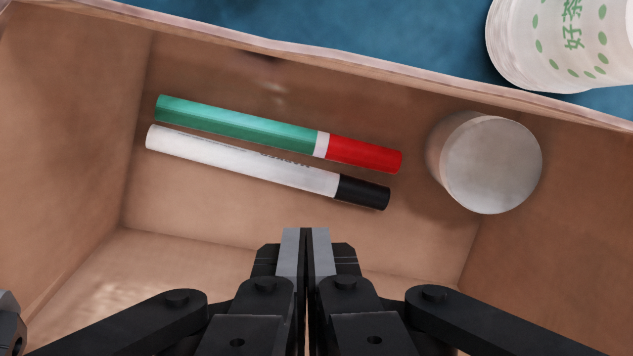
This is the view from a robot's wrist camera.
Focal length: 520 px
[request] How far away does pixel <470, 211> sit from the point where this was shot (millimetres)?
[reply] I'd estimate 329 mm.
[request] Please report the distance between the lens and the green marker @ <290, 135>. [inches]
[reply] Around 11.7 in.
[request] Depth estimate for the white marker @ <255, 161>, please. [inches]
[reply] About 11.8 in from the camera.
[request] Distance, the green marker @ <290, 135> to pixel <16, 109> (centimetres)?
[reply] I get 15.2 cm.
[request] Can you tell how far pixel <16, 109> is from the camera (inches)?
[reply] It's roughly 6.7 in from the lens.
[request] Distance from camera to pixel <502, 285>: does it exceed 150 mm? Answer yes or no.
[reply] yes
